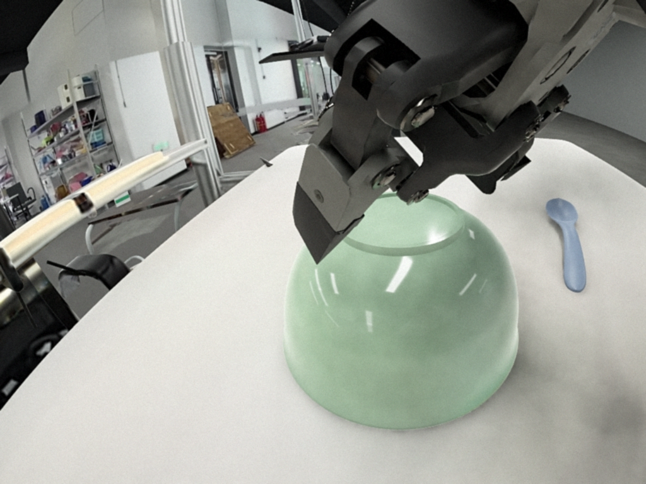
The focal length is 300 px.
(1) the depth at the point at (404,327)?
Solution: approx. 11cm
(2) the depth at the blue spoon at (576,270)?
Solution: approx. 17cm
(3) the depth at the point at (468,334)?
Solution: approx. 11cm
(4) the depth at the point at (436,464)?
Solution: approx. 10cm
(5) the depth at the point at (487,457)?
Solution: approx. 10cm
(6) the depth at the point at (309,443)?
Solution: approx. 12cm
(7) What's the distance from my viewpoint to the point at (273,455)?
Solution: approx. 12cm
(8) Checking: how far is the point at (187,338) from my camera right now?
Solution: approx. 20cm
